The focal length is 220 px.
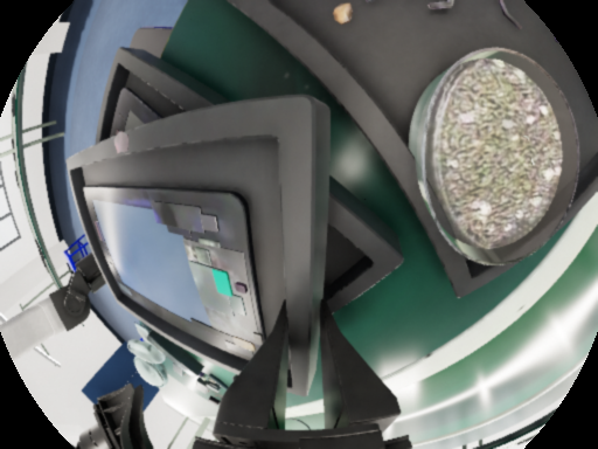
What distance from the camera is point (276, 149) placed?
91 mm

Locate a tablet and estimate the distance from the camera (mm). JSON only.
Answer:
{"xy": [200, 285], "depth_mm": 139}

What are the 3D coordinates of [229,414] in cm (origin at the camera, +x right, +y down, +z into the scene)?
(-2.5, 6.9, 5.5)

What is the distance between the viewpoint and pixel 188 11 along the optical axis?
105mm

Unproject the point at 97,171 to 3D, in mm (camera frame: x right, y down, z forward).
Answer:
(-202, -53, 149)

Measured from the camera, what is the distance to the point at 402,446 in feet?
0.142

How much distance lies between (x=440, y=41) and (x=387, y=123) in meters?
0.069

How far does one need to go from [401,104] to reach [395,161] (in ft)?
0.119

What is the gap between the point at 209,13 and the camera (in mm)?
105

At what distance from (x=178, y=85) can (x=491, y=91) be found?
18.3 centimetres

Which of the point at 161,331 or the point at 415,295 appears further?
the point at 161,331

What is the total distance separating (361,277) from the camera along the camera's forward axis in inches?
5.10

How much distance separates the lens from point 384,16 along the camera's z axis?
0.250 ft

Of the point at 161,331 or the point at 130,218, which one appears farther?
the point at 161,331

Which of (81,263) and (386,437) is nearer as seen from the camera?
(81,263)

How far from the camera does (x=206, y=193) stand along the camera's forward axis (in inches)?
4.15

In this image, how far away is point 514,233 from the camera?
8.7 cm

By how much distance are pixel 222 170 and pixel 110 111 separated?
0.586ft
